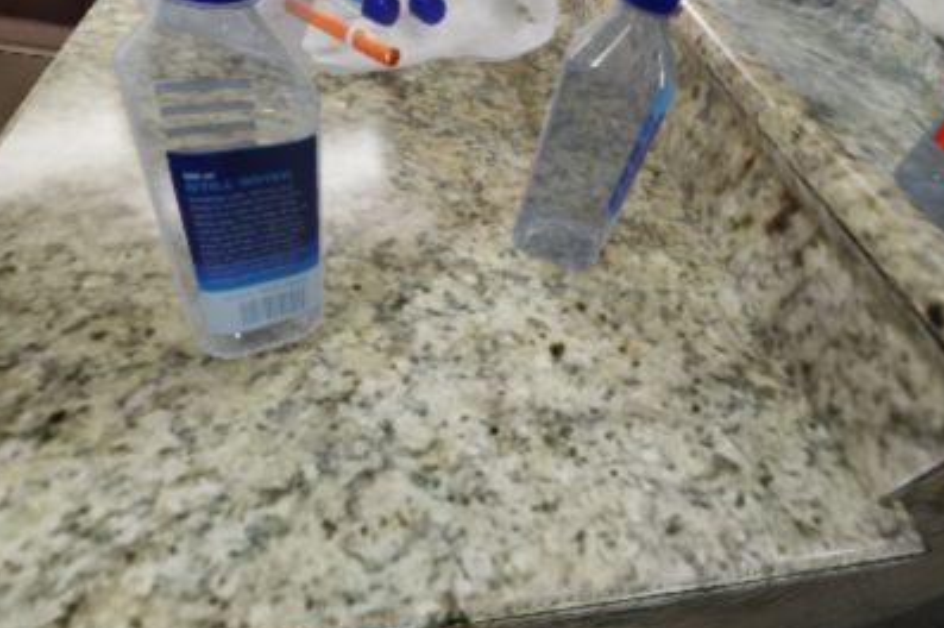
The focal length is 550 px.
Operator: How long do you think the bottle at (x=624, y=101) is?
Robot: Roughly 151 millimetres
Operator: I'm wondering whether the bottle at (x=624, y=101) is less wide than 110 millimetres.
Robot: Yes
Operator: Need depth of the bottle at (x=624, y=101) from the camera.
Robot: Roughly 282 millimetres
